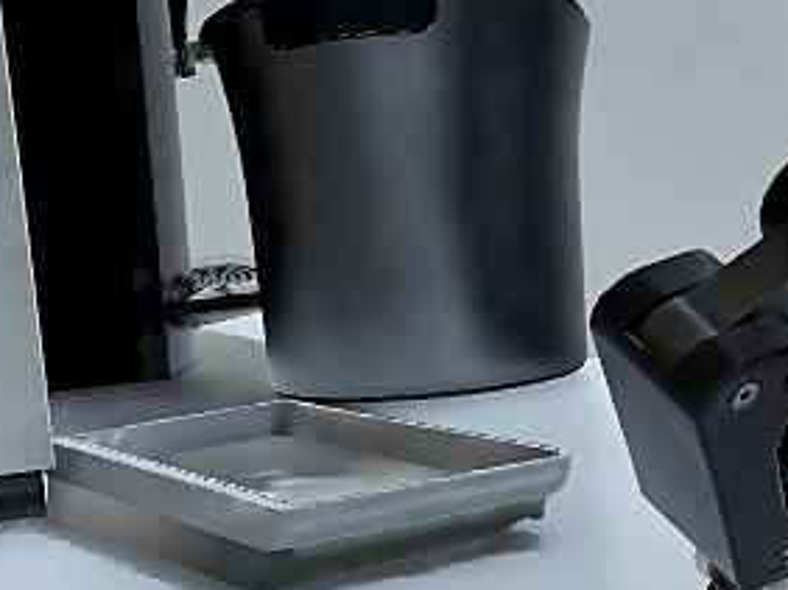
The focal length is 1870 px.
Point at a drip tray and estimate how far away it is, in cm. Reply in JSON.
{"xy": [250, 524], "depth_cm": 50.0}
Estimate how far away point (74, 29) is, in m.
0.905
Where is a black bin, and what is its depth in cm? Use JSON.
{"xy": [361, 4], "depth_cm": 76.6}
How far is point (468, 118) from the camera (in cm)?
77.9
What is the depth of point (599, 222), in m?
1.776
